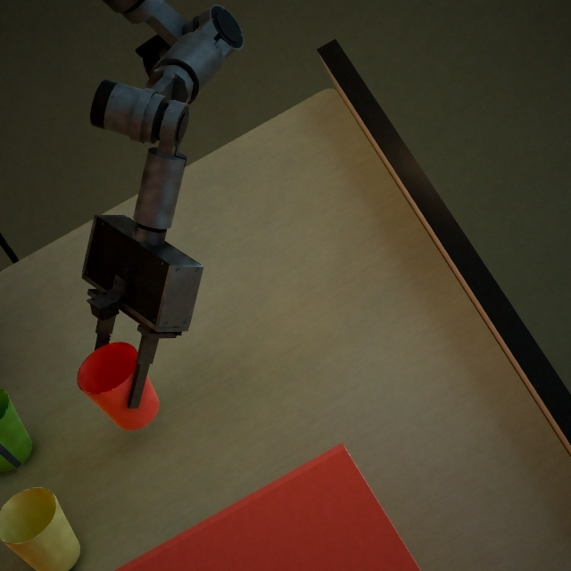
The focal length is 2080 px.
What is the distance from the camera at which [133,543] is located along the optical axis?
90.47 inches

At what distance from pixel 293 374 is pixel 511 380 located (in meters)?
0.273

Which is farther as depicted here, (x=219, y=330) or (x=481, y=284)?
(x=219, y=330)

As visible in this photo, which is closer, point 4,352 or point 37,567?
point 37,567

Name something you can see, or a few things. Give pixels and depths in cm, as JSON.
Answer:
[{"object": "yellow plastic cup", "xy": [36, 531], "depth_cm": 232.9}, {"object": "orange-red plastic cup", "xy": [116, 365], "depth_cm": 237.8}]

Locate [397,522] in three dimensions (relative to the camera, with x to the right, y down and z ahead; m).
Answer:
(0.117, 0.248, 2.170)

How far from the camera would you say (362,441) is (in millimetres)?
2267

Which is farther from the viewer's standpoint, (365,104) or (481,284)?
(365,104)

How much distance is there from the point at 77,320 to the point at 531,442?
67.8cm

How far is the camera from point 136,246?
7.481 ft

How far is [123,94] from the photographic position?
224.8 cm

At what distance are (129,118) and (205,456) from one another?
395 mm

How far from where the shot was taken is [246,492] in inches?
89.90

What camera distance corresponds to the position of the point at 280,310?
2.459m

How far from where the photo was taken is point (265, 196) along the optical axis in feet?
8.571

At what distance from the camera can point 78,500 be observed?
7.801ft

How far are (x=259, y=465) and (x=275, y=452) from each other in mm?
23

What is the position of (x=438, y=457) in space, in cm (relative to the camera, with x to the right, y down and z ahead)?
(16.3, 18.3, 220.9)
